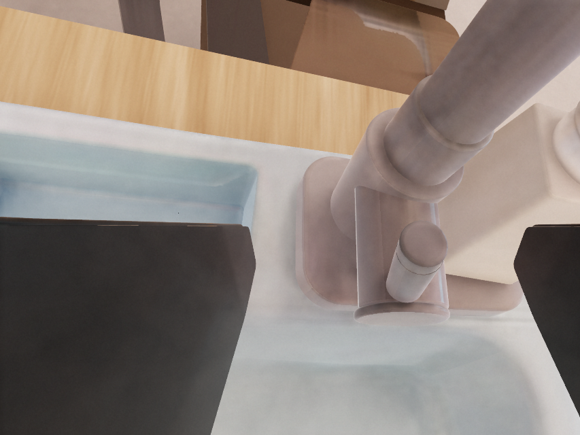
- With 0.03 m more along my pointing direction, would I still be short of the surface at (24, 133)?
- Yes.
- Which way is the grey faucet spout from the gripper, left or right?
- Right.
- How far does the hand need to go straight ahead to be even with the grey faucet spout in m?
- Approx. 0.013 m.
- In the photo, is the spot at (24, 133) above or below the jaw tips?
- Above.
